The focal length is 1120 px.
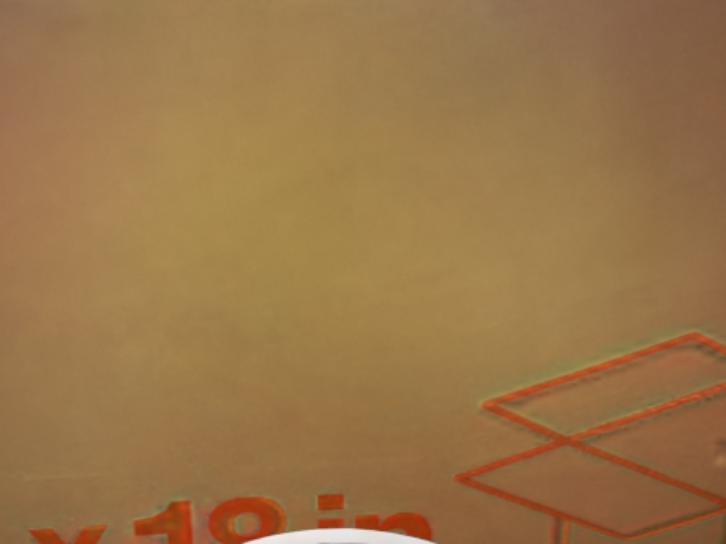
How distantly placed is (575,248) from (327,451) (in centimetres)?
8.6

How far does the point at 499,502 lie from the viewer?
1.033ft

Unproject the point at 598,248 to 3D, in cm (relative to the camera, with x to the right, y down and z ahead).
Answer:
(5.8, -0.6, 28.2)

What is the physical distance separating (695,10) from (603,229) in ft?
0.185

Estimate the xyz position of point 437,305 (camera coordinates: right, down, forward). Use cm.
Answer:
(1.9, 0.8, 28.7)

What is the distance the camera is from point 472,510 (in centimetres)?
31.5

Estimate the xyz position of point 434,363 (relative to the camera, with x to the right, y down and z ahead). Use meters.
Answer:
(0.019, 0.024, 0.295)

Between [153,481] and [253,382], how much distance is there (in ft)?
0.136

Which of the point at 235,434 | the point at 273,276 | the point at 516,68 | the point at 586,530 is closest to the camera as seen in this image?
the point at 516,68

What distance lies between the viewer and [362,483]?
0.310 meters

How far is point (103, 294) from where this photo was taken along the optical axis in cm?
27.8

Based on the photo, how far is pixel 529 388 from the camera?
0.986 ft

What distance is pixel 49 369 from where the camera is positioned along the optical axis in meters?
0.286

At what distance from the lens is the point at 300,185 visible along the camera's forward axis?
0.878 feet

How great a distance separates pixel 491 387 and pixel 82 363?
107 mm

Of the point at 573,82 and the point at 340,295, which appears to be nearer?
the point at 573,82

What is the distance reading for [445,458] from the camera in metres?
0.308

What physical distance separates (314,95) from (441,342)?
0.076 metres

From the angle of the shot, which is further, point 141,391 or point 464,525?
point 464,525

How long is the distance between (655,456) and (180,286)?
139 millimetres

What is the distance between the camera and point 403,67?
0.254 meters

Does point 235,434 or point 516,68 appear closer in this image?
point 516,68

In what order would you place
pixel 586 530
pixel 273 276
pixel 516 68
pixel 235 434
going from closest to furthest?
1. pixel 516 68
2. pixel 273 276
3. pixel 235 434
4. pixel 586 530
